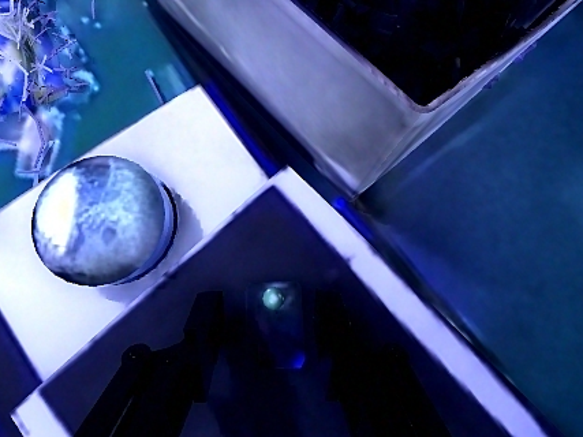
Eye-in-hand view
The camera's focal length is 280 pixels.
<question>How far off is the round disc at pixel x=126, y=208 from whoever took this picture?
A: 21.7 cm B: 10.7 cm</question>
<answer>B</answer>
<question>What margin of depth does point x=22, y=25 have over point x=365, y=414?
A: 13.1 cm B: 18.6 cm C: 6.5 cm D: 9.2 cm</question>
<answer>C</answer>
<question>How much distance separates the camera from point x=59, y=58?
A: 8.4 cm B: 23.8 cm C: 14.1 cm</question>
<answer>C</answer>
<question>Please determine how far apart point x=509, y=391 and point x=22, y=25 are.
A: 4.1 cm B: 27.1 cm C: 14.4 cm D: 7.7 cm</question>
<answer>B</answer>
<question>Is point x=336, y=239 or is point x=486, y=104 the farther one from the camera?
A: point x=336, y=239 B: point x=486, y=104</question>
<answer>B</answer>
